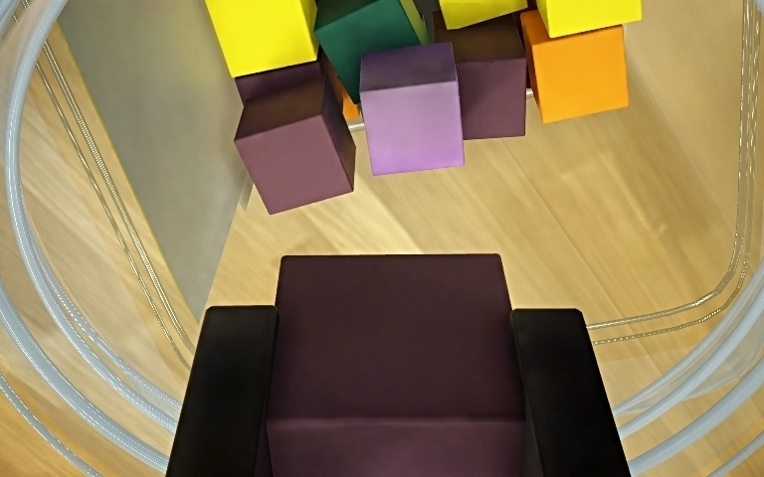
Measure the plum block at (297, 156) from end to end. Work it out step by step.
Physical size: about 3.4 cm
Edge pixels: (277, 89), (312, 202)
Size in pixels = sqrt((312 - 277)^2 + (202 - 89)^2) = 118 px
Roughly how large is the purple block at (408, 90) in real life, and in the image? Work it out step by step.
Physical size: about 3.5 cm
Edge pixels: (403, 47), (418, 170)
Size in pixels = sqrt((418 - 403)^2 + (170 - 47)^2) = 124 px
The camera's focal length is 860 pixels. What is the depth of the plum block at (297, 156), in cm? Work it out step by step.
Distance = focal length * physical size / size in pixels = 860 * 3.4 / 118 = 24.8 cm
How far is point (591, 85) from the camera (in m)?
0.244
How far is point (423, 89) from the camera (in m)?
0.216
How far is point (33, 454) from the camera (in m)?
0.415
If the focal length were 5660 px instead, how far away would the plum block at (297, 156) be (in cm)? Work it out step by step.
Distance = focal length * physical size / size in pixels = 5660 * 3.4 / 118 = 163.1 cm
